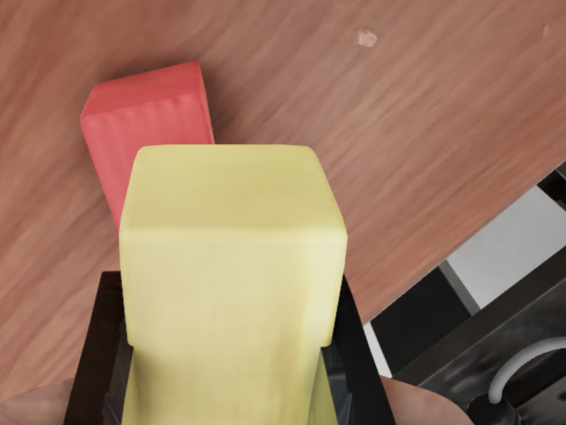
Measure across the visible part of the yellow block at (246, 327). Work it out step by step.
Actual span ≈ 2.9 cm
Opposite edges: (126, 327), (333, 327)
Span in pixels = 333 − 126 = 207 px
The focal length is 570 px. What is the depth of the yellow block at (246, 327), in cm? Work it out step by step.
Depth = focal length × actual span ÷ span in pixels = 570 × 2.9 ÷ 207 = 8.0 cm
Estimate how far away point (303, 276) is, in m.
0.07
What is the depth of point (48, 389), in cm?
7.9
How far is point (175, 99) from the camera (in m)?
0.13
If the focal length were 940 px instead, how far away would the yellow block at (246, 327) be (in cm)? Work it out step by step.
Depth = focal length × actual span ÷ span in pixels = 940 × 2.9 ÷ 207 = 13.2 cm
